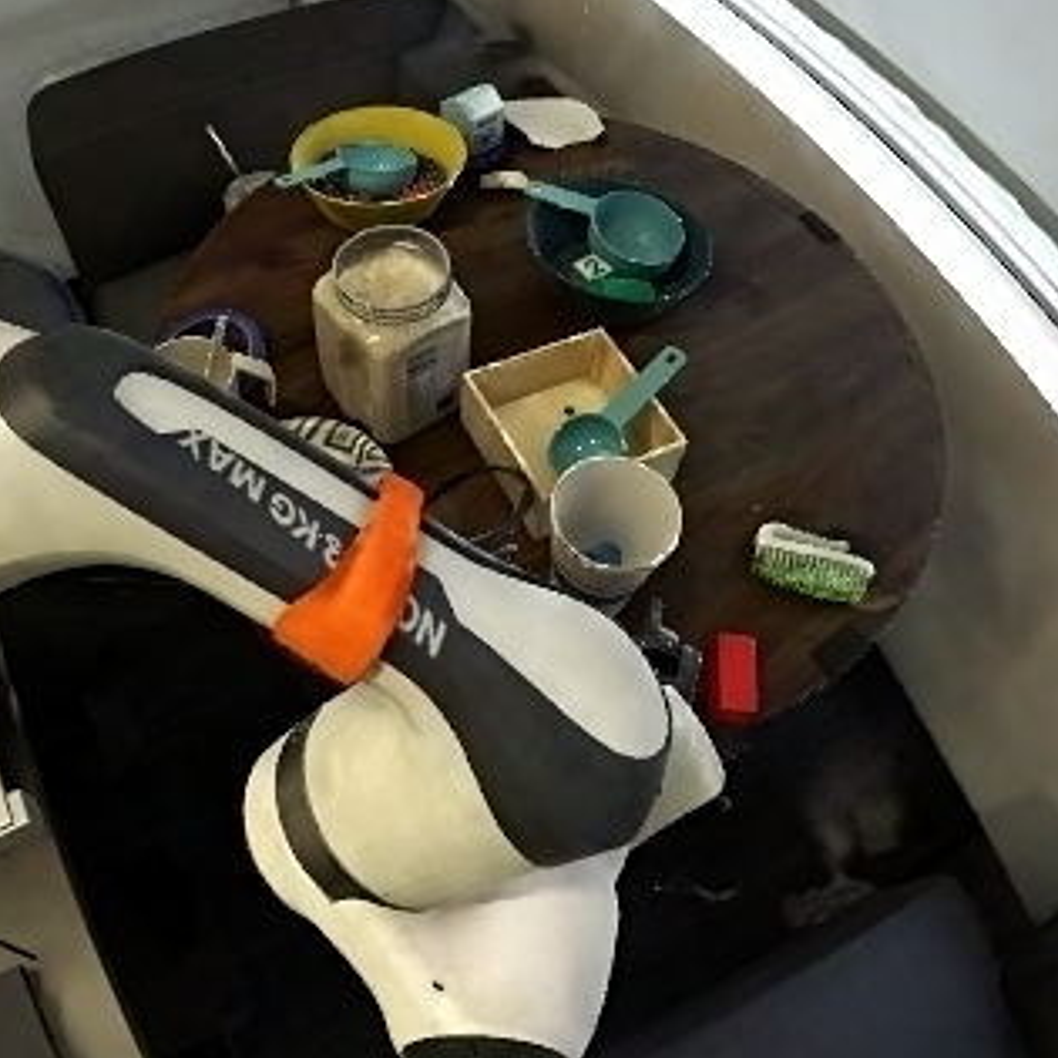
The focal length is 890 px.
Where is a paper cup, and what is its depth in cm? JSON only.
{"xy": [606, 498], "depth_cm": 62.8}
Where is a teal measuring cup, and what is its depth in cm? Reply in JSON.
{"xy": [629, 230], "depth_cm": 82.9}
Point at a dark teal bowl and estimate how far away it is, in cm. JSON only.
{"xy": [549, 236], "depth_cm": 81.0}
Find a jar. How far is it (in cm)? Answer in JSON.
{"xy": [418, 330], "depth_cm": 62.1}
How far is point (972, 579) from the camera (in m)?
1.389
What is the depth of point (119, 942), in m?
1.506
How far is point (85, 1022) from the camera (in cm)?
72.8
